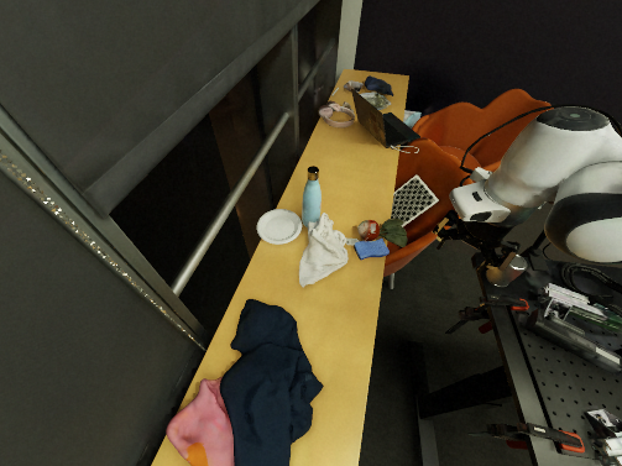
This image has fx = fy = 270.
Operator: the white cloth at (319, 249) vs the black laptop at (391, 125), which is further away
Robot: the black laptop
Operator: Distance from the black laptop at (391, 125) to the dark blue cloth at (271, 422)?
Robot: 1428 mm
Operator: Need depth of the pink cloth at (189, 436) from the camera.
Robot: 641 mm
